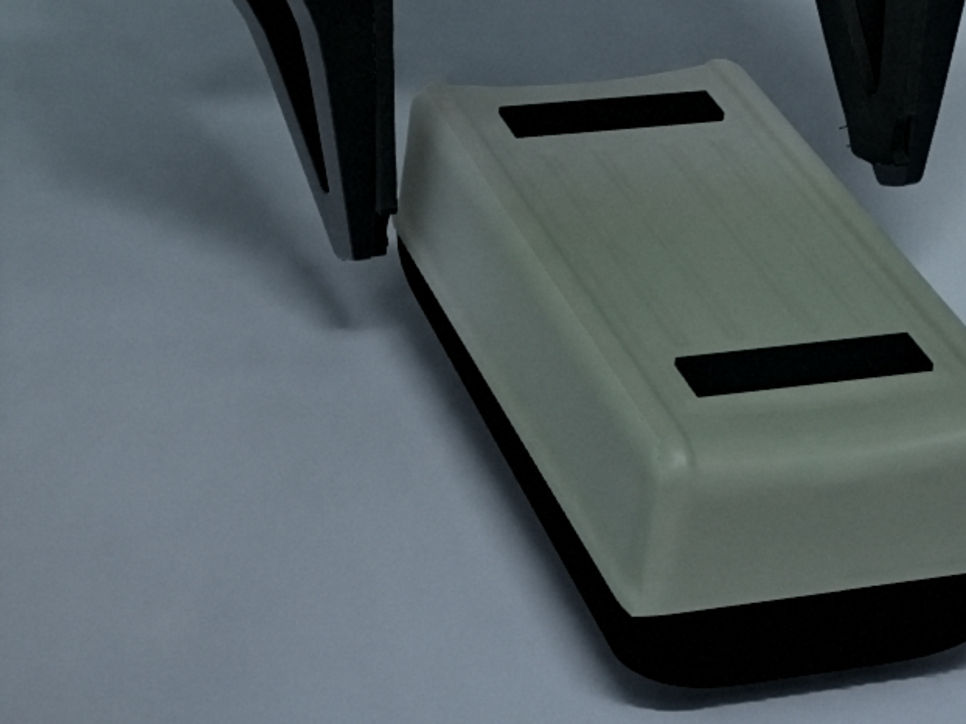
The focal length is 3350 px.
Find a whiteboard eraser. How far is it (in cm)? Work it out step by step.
Location: (556, 232)
Edges: (509, 467), (899, 250)
Size in the image = √((899 - 509)² + (467 - 250)²) = 446 px
True size ≈ 5.7 cm
Depth = focal length × true size / size in the image = 3350 × 5.7 / 446 = 42.8 cm
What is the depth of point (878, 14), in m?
0.51
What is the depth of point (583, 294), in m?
0.42
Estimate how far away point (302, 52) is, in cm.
47.6
